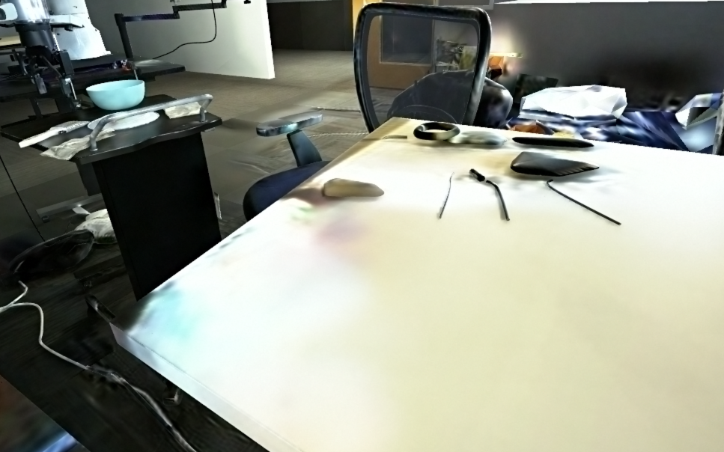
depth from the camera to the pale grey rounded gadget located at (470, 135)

The pale grey rounded gadget located at (470, 135) is at a depth of 77.5 cm.

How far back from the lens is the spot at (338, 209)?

The distance from the camera to the spot at (338, 209) is 57.5 cm.

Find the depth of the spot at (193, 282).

Seen from the camera, the spot at (193, 282) lies at a depth of 43.9 cm.

